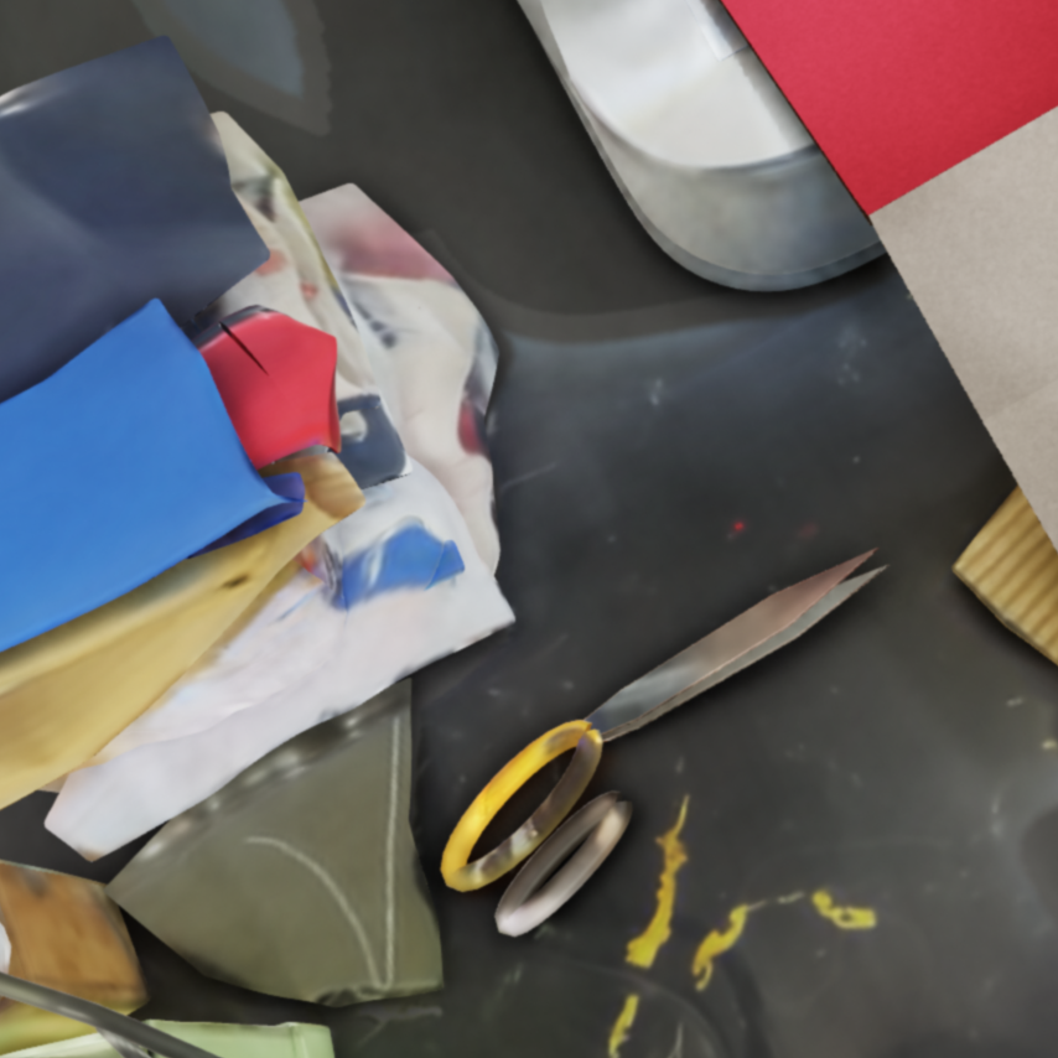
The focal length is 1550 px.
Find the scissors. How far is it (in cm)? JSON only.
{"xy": [752, 631], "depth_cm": 50.8}
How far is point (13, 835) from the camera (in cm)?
59.7
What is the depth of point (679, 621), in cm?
53.3
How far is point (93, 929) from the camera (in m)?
0.54
